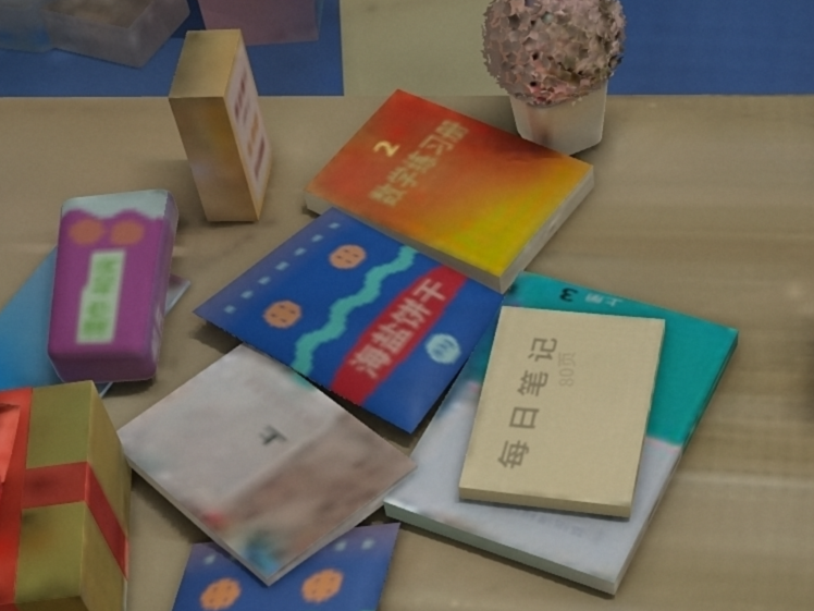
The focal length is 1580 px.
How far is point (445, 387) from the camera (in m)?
1.357
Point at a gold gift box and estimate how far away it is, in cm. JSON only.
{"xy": [29, 532], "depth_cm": 121.9}
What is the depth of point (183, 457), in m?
1.354
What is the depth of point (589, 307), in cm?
137.5
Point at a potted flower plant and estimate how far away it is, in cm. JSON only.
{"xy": [542, 55], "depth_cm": 138.7}
